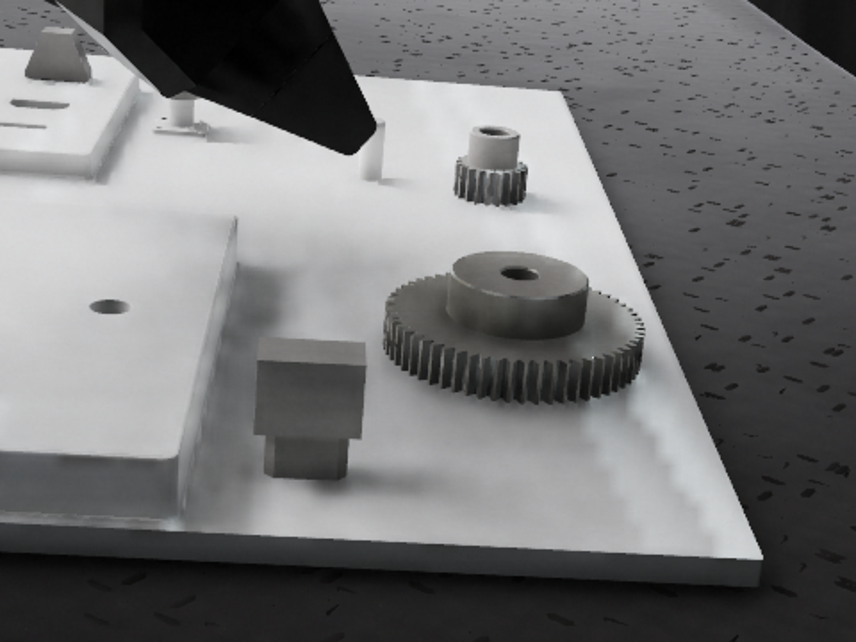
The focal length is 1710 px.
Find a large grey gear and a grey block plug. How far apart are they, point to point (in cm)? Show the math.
Large grey gear: at (485, 296), depth ≈ 39.4 cm
Grey block plug: at (293, 387), depth ≈ 33.0 cm
Gap in the image plane ≈ 4.0 cm
Depth gap = 39.4 - 33.0 = 6.4 cm
Total distance = √(gap in the image plane² + depth gap²) = √(4.0² + 6.4²) = 7.5 cm
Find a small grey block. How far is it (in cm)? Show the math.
Location: (50, 59)
Edge pixels: (32, 52), (87, 56)
Apparent span = √((87 - 32)² + (56 - 52)²) = 55 px
Real span ≈ 1.8 cm
Distance from the camera = focal length · real span / apparent span = 1710 · 1.8 / 55 = 56.0 cm
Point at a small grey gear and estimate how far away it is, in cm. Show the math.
Location: (485, 163)
Edge pixels: (456, 163), (527, 169)
Apparent span = √((527 - 456)² + (169 - 163)²) = 71 px
Real span ≈ 2.2 cm
Distance from the camera = focal length · real span / apparent span = 1710 · 2.2 / 71 = 53.0 cm
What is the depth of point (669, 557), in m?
0.325
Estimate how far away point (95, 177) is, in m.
0.514
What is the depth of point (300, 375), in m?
0.329
